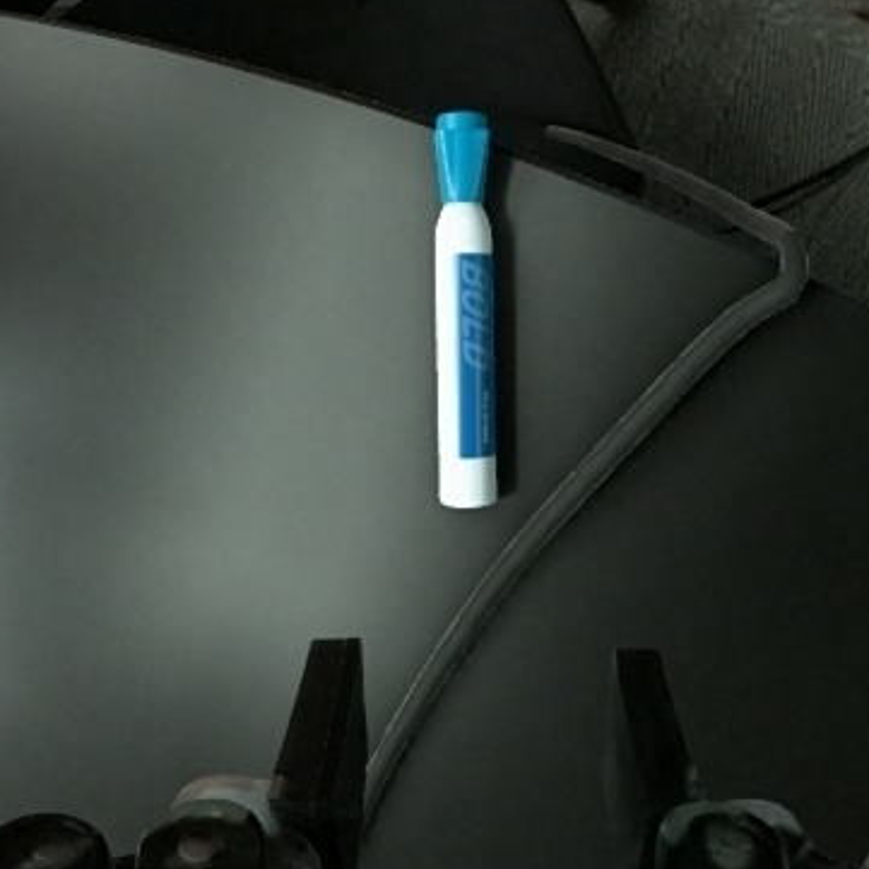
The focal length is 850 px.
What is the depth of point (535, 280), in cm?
26.1
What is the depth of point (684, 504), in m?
0.268
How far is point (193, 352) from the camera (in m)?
0.296
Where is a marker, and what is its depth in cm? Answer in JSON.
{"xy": [468, 398], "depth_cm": 25.8}
